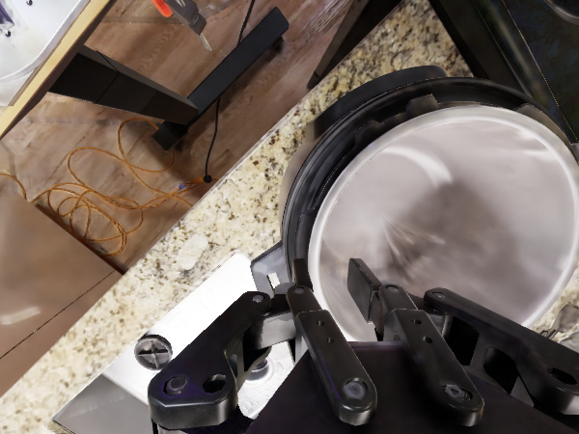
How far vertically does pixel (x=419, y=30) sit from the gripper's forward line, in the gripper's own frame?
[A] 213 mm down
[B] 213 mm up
B
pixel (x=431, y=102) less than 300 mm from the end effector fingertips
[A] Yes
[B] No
A
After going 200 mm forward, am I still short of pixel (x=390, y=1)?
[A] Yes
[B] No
A
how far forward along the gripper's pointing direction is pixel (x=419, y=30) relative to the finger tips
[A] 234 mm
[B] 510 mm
A
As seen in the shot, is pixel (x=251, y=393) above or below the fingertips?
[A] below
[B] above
A
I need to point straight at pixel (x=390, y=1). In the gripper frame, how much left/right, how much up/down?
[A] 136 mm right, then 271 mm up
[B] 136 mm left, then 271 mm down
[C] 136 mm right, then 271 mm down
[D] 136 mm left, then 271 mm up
A
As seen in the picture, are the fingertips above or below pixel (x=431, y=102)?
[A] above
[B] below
B
